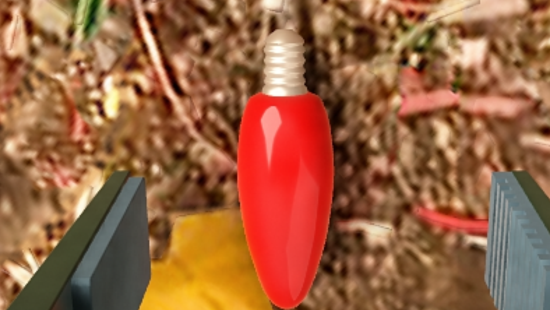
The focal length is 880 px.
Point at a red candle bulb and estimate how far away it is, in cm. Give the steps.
Location: (291, 247)
Edges: (285, 29), (285, 308)
Span in the image = 308 - 29 = 279 px
Actual span ≈ 7.0 cm
Depth = focal length · actual span / span in the image = 880 · 7.0 / 279 = 22.1 cm
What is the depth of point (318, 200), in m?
0.214
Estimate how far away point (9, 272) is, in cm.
24.0
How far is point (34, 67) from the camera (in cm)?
22.4
